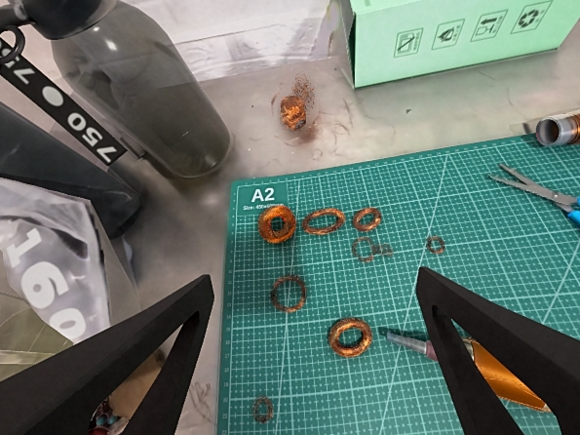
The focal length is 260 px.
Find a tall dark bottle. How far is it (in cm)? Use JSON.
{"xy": [92, 55], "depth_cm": 21.1}
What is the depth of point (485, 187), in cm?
27.5
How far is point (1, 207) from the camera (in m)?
0.192
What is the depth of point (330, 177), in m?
0.321
